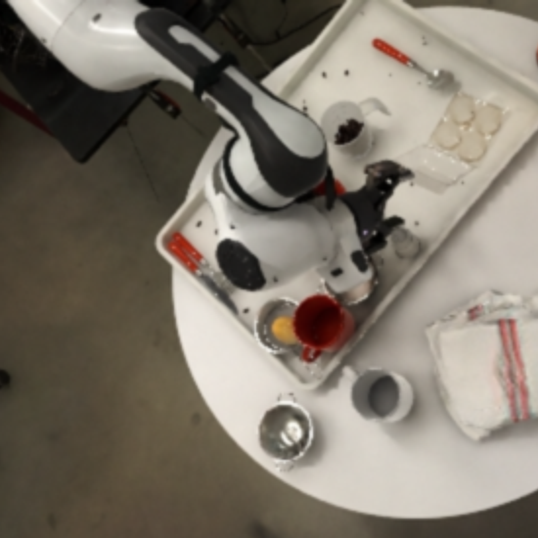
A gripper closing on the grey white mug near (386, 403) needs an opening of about 10.0 cm.
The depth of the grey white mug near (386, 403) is 107.0 cm.
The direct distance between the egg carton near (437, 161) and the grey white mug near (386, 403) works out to 41.5 cm.
